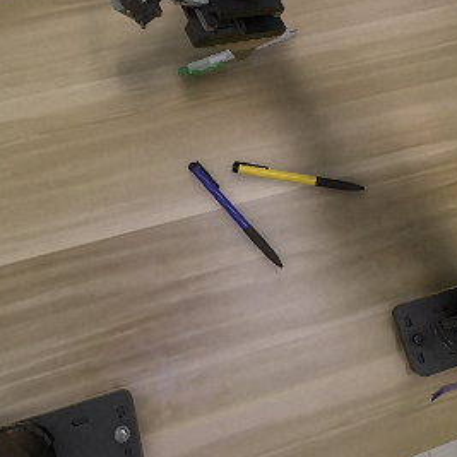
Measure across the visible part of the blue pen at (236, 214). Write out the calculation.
Physical size: about 14.6 cm
Edges: (191, 162), (282, 268)
Apparent size = sqrt((282 - 191)^2 + (268 - 162)^2) = 140 px
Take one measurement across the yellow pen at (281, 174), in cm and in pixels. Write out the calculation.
Physical size: about 14.7 cm
Edges: (231, 166), (364, 188)
Apparent size = sqrt((364 - 231)^2 + (188 - 166)^2) = 135 px
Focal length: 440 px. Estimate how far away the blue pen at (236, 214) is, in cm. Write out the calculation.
Distance from the camera = focal length * physical size / apparent size = 440 * 14.6 / 140 = 45.9 cm
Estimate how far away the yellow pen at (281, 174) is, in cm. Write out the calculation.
Distance from the camera = focal length * physical size / apparent size = 440 * 14.7 / 135 = 47.9 cm
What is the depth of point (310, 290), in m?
0.450
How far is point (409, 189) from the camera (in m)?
0.487
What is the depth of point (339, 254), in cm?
46.2
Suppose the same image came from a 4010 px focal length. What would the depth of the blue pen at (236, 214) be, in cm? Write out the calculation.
Distance from the camera = focal length * physical size / apparent size = 4010 * 14.6 / 140 = 418.2 cm
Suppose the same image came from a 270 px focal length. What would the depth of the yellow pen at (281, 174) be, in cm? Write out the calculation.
Distance from the camera = focal length * physical size / apparent size = 270 * 14.7 / 135 = 29.4 cm
